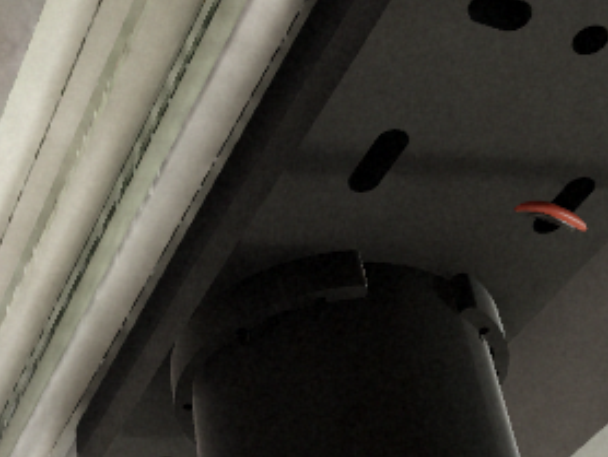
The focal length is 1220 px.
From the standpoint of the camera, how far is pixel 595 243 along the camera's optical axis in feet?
0.79

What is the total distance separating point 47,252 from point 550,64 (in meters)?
0.14

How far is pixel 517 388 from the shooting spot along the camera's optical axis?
0.29 m

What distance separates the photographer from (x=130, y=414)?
0.867 ft

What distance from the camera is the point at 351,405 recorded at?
0.702 ft

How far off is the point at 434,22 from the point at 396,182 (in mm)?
36

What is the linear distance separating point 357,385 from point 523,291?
0.168 ft

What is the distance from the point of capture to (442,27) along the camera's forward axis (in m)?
0.20

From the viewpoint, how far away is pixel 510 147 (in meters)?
0.22

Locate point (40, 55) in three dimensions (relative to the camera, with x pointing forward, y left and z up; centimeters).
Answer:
(24.5, 5.3, 3.4)

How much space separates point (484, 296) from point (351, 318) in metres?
0.03

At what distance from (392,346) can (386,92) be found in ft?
0.16

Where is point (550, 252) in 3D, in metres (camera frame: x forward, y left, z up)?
(0.242, -0.048, -0.005)

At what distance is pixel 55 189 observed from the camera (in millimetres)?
284

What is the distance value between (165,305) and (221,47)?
0.237 feet

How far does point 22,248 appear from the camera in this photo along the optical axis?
29.9cm

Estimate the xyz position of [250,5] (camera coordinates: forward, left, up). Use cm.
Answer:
(22.3, 1.0, 4.0)

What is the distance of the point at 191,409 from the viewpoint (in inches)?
9.86
